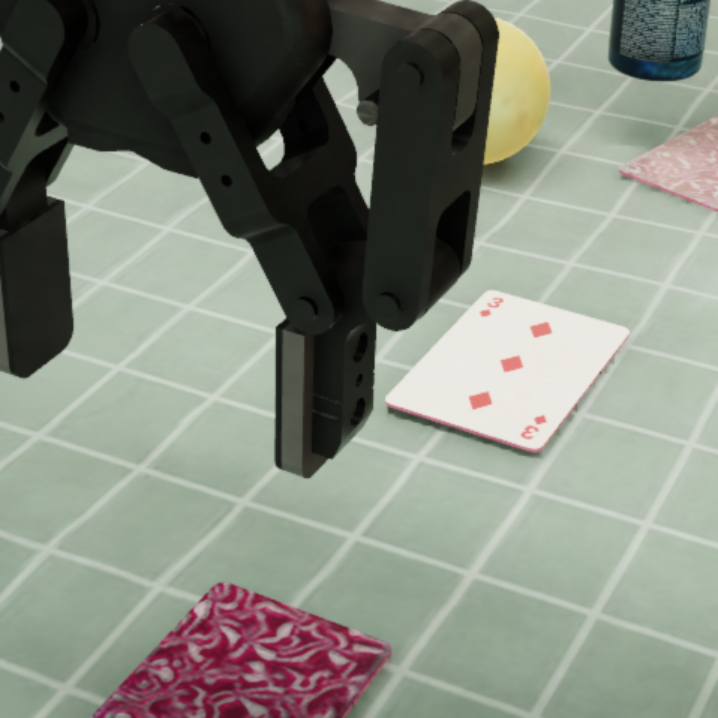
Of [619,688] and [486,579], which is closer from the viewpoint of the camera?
[619,688]

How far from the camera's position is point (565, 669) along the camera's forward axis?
47.2 cm

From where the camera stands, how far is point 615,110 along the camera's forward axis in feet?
2.576

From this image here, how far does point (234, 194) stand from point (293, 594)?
19.7 cm

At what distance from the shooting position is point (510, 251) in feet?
2.203

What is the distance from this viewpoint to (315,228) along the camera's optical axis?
0.352m

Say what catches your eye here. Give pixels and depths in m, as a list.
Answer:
- blue spray bottle [651, 27]: 0.709 m
- playing card [526, 388]: 0.584 m

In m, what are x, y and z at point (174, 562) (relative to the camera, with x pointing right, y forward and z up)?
(-0.054, 0.507, -0.060)

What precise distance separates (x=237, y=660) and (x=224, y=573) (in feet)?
0.129

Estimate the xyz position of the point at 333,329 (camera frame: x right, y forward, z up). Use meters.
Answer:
(-0.005, 0.343, 0.006)

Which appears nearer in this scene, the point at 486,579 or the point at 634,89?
the point at 486,579

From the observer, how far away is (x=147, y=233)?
0.680 metres

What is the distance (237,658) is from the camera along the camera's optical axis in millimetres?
470

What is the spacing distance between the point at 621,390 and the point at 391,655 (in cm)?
15.7

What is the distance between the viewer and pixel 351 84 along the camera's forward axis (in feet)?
2.650

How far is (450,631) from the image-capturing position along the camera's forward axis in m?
0.484

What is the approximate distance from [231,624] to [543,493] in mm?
115
